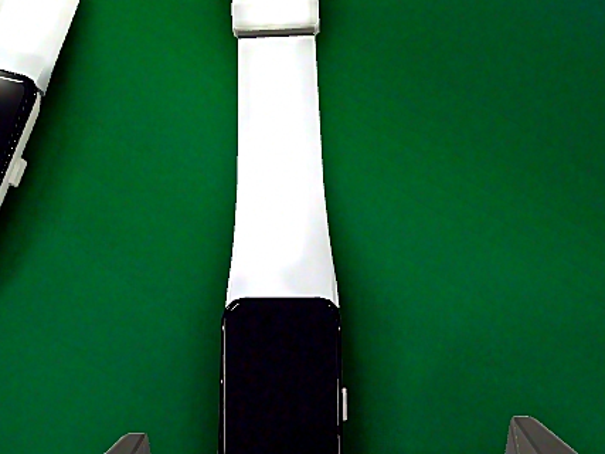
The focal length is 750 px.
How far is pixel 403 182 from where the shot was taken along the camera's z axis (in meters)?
0.17

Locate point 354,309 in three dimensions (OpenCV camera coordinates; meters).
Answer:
(0.011, 0.018, 0.161)

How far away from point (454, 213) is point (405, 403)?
0.139 feet

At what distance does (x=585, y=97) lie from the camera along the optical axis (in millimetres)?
173

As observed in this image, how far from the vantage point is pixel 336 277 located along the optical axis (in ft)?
0.54

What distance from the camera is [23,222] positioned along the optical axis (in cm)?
16.8

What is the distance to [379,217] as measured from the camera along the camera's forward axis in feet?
0.55

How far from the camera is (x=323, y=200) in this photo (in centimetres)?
16.5

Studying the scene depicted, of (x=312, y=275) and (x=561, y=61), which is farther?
(x=561, y=61)

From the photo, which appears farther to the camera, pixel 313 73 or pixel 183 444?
pixel 313 73

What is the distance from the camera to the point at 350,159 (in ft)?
0.56

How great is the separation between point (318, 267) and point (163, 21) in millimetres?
73

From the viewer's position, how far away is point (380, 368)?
0.16 m

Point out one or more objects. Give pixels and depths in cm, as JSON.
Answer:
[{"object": "white watch strap", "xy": [276, 108], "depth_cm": 17.2}]

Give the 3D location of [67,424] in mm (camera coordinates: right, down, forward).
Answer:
(-49, 41, 156)

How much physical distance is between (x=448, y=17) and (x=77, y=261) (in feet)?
0.34
